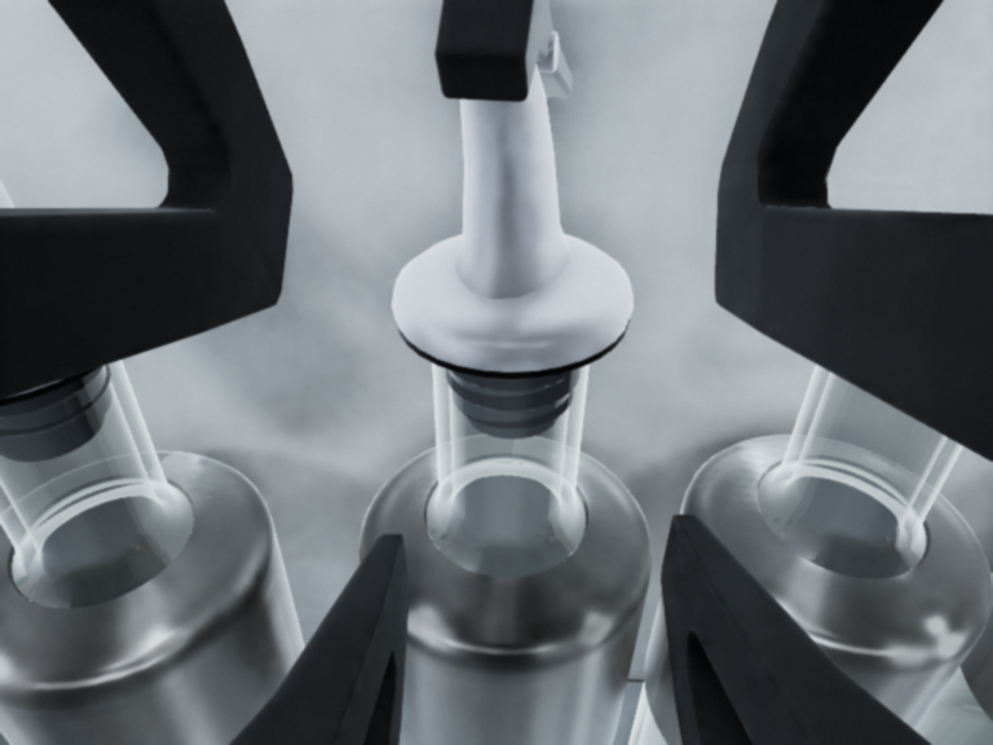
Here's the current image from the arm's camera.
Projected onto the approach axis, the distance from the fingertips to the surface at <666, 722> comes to 12 mm.
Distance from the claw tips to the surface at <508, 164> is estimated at 54 mm.
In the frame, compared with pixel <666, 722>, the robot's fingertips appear higher.
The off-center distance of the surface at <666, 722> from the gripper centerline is 31 mm to the right.
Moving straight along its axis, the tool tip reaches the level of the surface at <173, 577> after 7 mm.
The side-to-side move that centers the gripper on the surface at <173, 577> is 58 mm to the left.
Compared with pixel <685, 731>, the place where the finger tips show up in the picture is higher.
